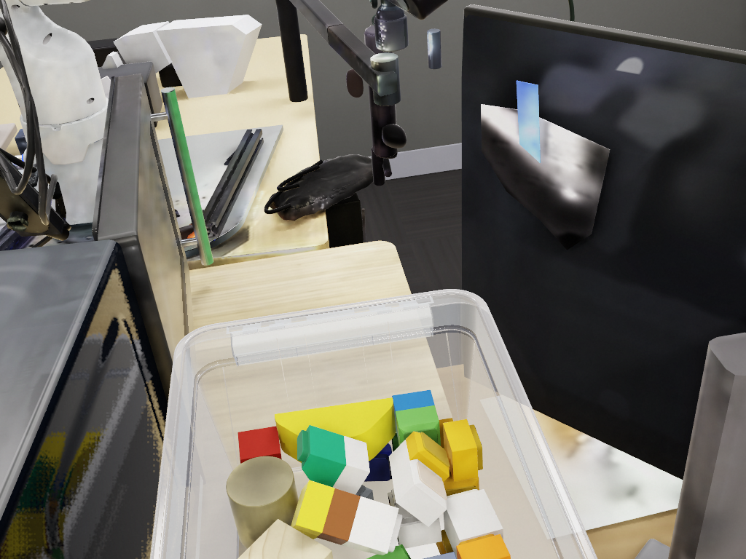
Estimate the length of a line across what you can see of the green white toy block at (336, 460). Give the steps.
Real size ≈ 5.6 cm
Opposite edges: (297, 448), (369, 471)
Apparent size = sqrt((369 - 297)^2 + (471 - 448)^2) = 76 px
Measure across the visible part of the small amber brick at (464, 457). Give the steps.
Real size ≈ 4.4 cm
Opposite edges: (458, 420), (468, 478)
Apparent size = sqrt((468 - 458)^2 + (478 - 420)^2) = 59 px
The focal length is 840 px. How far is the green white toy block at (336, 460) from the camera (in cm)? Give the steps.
Distance = focal length * real size / apparent size = 840 * 5.6 / 76 = 61.9 cm
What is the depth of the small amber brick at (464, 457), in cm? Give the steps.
Distance = focal length * real size / apparent size = 840 * 4.4 / 59 = 62.6 cm
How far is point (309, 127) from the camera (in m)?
1.45
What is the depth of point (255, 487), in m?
0.63
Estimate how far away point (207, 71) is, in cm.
158.2
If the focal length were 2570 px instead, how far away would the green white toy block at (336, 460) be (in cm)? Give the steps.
Distance = focal length * real size / apparent size = 2570 * 5.6 / 76 = 189.4 cm
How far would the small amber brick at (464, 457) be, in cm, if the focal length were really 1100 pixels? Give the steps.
Distance = focal length * real size / apparent size = 1100 * 4.4 / 59 = 82.0 cm
